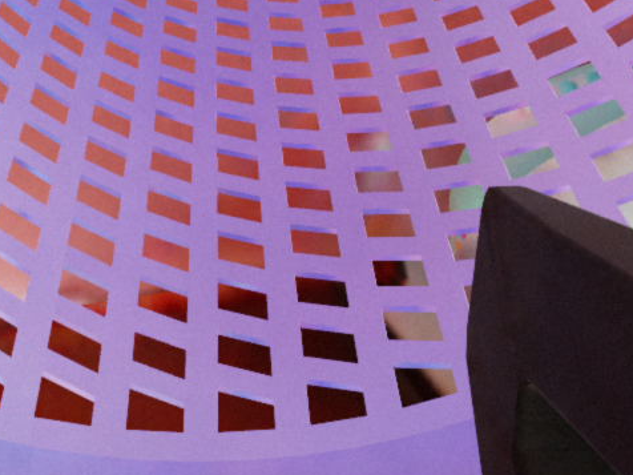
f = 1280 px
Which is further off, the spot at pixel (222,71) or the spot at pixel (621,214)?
the spot at pixel (222,71)
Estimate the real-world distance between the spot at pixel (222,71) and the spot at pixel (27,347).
approx. 0.112 metres
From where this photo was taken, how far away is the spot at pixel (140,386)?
approx. 0.238 metres
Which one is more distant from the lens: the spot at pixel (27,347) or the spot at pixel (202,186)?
the spot at pixel (202,186)
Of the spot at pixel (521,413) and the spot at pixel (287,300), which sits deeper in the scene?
the spot at pixel (287,300)
